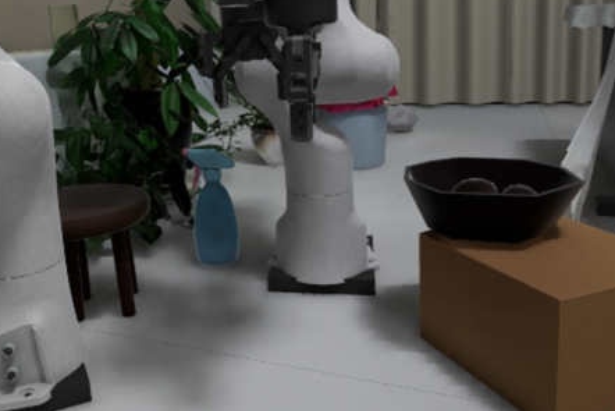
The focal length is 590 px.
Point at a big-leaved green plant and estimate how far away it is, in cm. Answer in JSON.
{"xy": [142, 68], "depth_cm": 154.6}
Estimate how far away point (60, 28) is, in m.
1.549
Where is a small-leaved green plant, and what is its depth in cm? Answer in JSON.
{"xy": [259, 117], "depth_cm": 185.3}
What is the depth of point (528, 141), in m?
1.947
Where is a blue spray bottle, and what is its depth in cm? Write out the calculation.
Location: (209, 237)
Edge pixels: (216, 181), (216, 264)
Size in pixels = 264 - 181 = 83 px
True size ≈ 15.2 cm
Depth = focal length × true size / size in pixels = 590 × 15.2 / 83 = 108.0 cm
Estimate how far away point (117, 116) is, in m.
1.324
